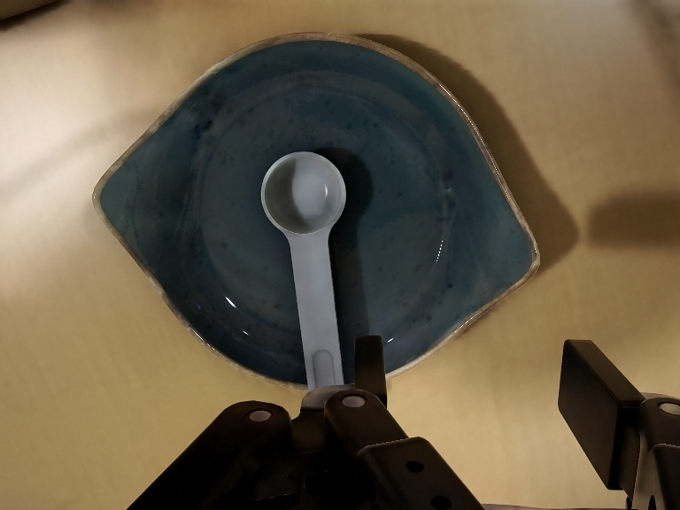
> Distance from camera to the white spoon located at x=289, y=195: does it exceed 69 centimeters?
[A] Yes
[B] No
[B] No
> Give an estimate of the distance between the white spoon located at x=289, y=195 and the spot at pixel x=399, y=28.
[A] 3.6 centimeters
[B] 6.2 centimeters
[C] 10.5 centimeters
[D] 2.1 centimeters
[C] 10.5 centimeters
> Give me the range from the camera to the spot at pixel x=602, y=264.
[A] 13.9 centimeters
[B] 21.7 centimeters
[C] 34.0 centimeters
[C] 34.0 centimeters
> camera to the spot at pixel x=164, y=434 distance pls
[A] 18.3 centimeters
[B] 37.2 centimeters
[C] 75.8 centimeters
[B] 37.2 centimeters
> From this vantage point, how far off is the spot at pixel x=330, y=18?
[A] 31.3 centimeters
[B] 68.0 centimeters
[A] 31.3 centimeters
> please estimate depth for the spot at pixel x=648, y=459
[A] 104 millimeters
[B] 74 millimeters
[A] 104 millimeters
